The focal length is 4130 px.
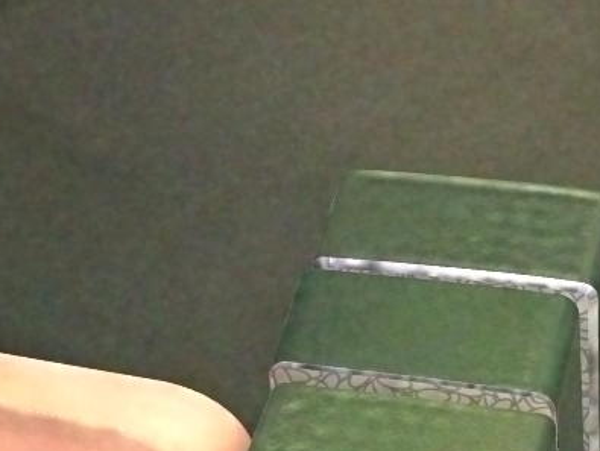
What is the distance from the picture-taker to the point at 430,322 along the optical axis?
0.53 metres

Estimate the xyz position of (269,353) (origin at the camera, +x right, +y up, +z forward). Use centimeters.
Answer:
(-0.4, -1.8, 58.8)

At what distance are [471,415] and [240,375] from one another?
0.07 metres

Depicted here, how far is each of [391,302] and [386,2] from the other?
0.13m

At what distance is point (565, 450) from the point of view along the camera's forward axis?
0.53 meters

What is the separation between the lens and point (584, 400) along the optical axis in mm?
548

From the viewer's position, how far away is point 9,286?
0.60 metres

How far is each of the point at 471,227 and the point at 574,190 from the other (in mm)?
16

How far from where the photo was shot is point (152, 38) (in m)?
0.65

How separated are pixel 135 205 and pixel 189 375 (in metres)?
0.04

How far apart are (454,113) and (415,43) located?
20mm

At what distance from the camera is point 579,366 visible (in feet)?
1.77

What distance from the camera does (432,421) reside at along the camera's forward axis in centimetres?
51.6

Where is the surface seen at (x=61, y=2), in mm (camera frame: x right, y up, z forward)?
(-38, 36, 662)

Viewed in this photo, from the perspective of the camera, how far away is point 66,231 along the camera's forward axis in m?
0.61

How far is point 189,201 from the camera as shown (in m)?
0.62

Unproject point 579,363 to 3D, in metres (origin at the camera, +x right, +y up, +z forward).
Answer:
(0.037, -0.018, 0.539)
